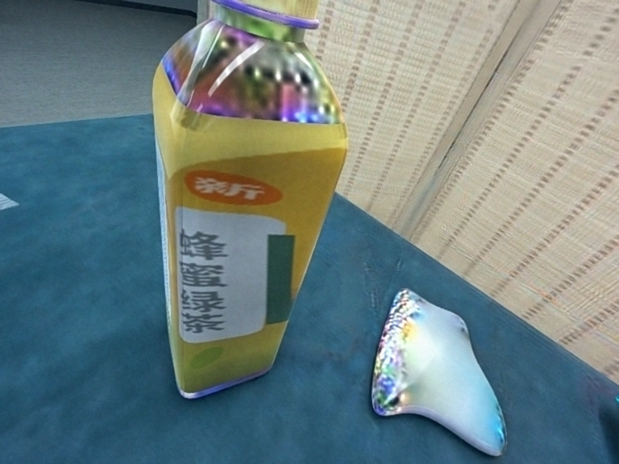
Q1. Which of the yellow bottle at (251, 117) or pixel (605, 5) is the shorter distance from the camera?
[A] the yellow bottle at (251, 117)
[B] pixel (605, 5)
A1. [A] the yellow bottle at (251, 117)

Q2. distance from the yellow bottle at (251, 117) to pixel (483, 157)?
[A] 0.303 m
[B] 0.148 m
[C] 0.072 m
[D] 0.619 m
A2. [D] 0.619 m

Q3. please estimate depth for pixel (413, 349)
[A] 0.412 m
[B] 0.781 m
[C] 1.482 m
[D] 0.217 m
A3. [D] 0.217 m

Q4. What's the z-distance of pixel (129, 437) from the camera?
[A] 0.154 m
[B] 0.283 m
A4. [A] 0.154 m

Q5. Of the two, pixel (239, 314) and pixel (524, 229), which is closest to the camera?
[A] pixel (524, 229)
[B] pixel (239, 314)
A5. [B] pixel (239, 314)

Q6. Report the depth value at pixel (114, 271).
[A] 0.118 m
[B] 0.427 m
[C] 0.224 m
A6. [C] 0.224 m

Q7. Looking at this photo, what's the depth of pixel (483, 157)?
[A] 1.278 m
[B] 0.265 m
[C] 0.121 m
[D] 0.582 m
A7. [D] 0.582 m

